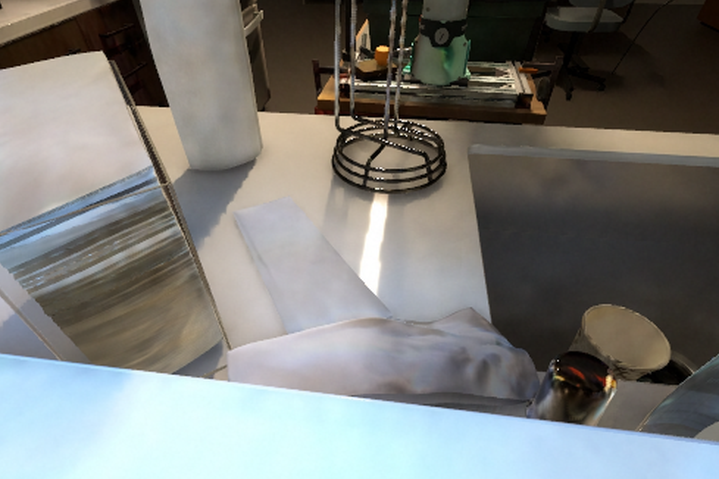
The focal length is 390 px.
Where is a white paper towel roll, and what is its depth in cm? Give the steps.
Position in the image: (206, 30)
Edge pixels: (158, 72), (248, 50)
Span in the image = √((248 − 158)² + (72 − 50)²) = 93 px
Real span ≈ 11.6 cm
Distance from the camera = focal length × real span ÷ span in the image = 390 × 11.6 ÷ 93 = 48.6 cm
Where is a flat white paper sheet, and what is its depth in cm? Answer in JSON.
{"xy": [315, 287], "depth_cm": 39.9}
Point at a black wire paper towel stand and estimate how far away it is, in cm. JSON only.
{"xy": [343, 135], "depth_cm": 57.4}
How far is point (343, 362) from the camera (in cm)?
29.1
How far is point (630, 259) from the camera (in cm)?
67.5
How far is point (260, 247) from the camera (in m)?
0.442
